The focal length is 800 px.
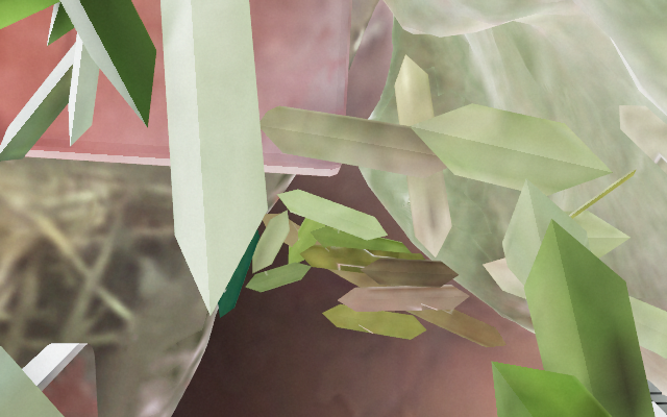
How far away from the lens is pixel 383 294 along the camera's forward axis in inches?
16.58

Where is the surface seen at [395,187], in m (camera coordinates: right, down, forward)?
(0.034, -0.012, 0.438)

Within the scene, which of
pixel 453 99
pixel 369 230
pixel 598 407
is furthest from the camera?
pixel 453 99

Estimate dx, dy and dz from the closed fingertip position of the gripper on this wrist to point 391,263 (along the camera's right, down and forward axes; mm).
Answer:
(30, -7, 232)

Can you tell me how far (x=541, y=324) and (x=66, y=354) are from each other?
8.1cm

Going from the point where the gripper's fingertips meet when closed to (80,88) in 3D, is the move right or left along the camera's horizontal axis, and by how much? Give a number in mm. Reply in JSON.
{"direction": "left", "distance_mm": 24}

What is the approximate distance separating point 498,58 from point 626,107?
15.8 cm

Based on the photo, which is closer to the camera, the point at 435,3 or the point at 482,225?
the point at 435,3

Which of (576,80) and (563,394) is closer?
(563,394)

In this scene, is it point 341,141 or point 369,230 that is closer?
point 341,141

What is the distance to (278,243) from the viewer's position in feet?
1.436

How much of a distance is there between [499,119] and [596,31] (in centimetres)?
8.2

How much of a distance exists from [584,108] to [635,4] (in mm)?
136

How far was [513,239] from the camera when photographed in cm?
12.0

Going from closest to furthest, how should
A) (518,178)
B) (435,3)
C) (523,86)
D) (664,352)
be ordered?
(518,178) < (435,3) < (664,352) < (523,86)

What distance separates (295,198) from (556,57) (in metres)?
0.193

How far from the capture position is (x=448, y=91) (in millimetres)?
451

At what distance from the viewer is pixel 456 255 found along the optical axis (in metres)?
0.442

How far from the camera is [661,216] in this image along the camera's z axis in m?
0.244

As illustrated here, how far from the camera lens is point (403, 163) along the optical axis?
8.25 inches

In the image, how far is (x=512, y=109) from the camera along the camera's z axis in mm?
355

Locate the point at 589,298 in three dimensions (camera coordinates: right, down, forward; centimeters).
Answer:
(3.1, 1.1, 9.6)

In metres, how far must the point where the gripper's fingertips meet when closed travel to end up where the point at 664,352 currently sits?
0.132

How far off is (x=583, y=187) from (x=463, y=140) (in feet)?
0.601

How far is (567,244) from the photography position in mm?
94

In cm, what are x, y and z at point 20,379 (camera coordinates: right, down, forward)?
(-4.4, 2.4, 11.3)

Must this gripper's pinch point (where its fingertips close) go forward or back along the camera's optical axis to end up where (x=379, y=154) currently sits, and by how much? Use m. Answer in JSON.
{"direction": "forward", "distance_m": 0.058}
